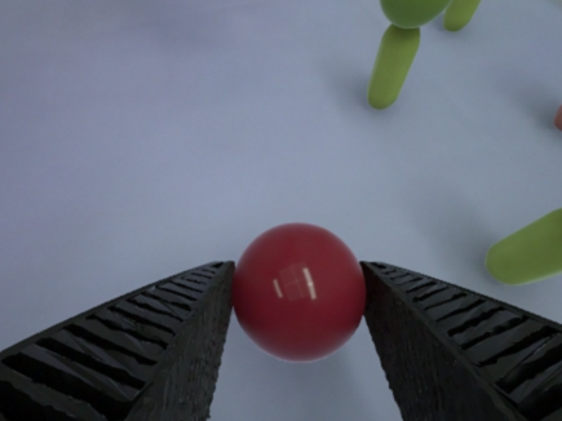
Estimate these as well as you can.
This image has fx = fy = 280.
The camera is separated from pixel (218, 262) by 7.5 centimeters.
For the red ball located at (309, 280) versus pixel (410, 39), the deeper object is pixel (410, 39).
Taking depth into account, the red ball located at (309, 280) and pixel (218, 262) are 2.7 centimeters apart.
